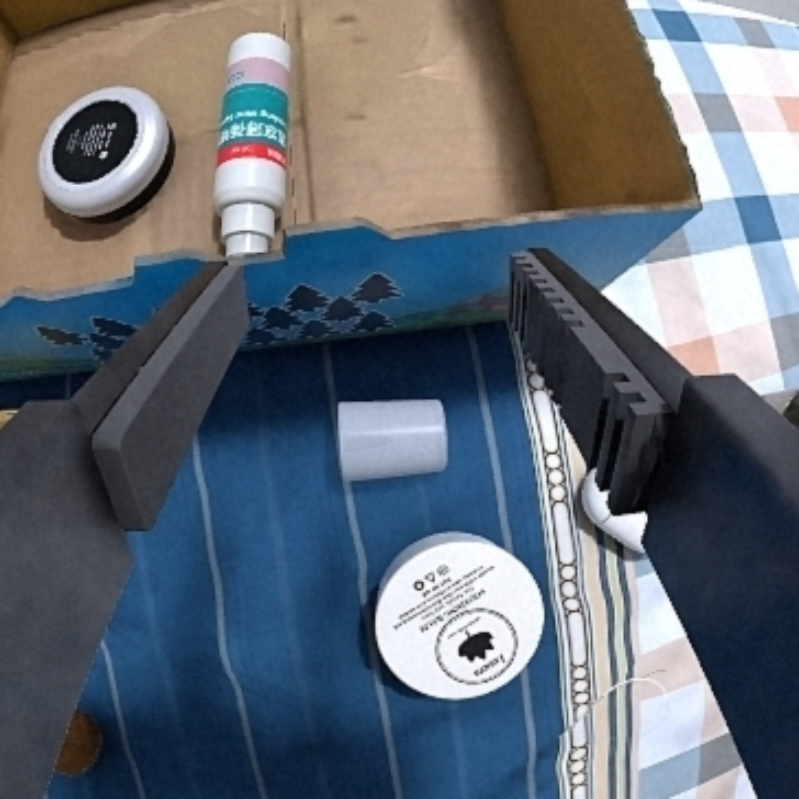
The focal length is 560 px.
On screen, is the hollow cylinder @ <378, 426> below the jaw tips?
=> Yes.
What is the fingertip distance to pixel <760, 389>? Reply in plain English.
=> Something like 26.6 centimeters.
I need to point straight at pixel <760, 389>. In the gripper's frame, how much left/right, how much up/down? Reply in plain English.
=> To center pixel <760, 389> on the tool axis, the gripper moves 20.9 centimeters to the right and 9.8 centimeters down.
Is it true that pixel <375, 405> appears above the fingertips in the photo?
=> No.
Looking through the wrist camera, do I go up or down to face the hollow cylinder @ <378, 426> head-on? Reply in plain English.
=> Down in the wrist-cam view.
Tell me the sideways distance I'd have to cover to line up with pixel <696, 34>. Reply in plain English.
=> Just about 22.5 centimeters to the right.
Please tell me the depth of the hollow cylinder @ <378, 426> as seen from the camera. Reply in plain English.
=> The hollow cylinder @ <378, 426> sits about 22.6 centimeters away.
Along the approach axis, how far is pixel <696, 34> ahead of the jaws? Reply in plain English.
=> Pixel <696, 34>: 27.7 centimeters.
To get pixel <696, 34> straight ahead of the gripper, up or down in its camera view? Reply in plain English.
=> Direction: up.
